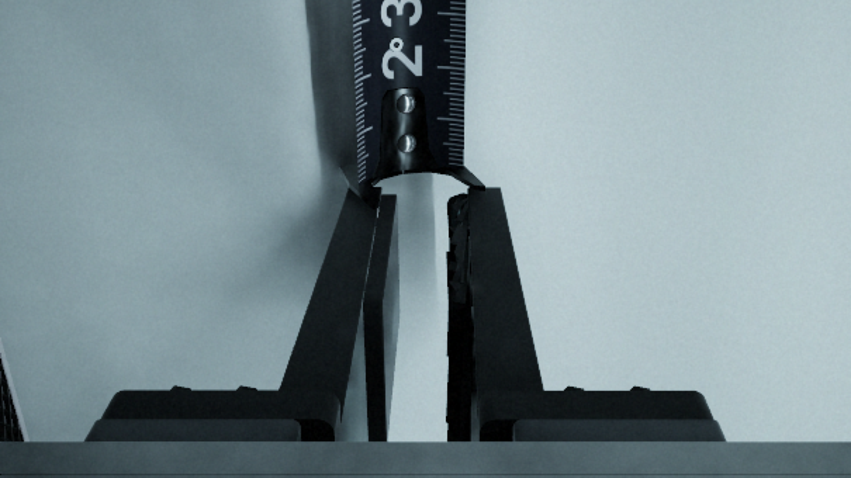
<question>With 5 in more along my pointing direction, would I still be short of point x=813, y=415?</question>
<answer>No.</answer>
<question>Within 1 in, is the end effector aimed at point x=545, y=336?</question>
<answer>No.</answer>
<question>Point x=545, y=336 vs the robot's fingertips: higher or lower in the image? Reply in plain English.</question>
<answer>Point x=545, y=336 is lower in the image.</answer>
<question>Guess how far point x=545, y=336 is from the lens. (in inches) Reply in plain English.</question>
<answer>I'd say 9.2 in.</answer>
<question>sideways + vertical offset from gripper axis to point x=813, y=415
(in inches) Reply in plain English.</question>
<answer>4.4 in to the right and 3.2 in down, roughly.</answer>
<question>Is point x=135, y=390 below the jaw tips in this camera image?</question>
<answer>Yes.</answer>
